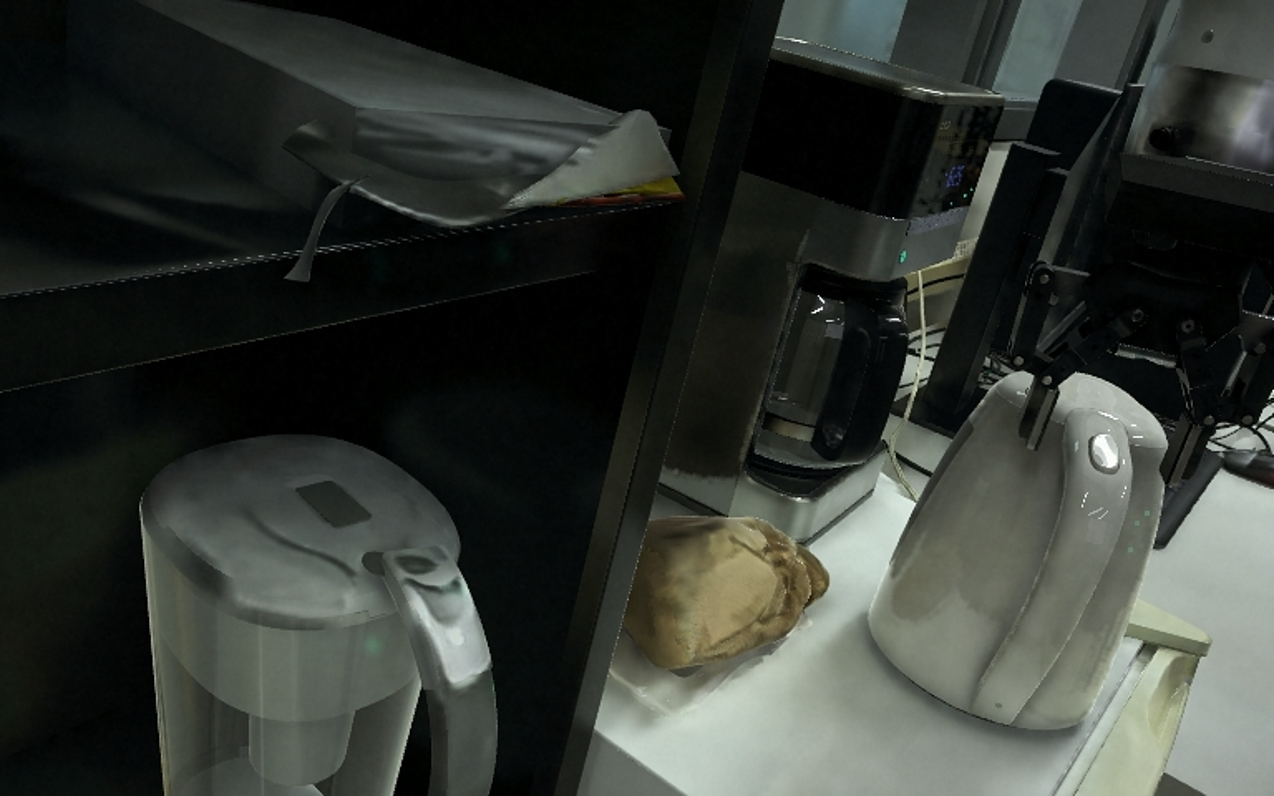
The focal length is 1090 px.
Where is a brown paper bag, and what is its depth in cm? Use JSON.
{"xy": [734, 607], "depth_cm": 67.1}
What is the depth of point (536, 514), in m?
0.58
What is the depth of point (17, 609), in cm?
63.1
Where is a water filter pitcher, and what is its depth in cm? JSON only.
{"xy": [286, 672], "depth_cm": 50.9}
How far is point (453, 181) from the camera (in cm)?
38.2
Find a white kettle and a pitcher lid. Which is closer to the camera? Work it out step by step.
White kettle: at (1004, 622), depth ≈ 68.0 cm
Pitcher lid: at (257, 554), depth ≈ 50.5 cm
Depths: 50.5 < 68.0
Closer: pitcher lid
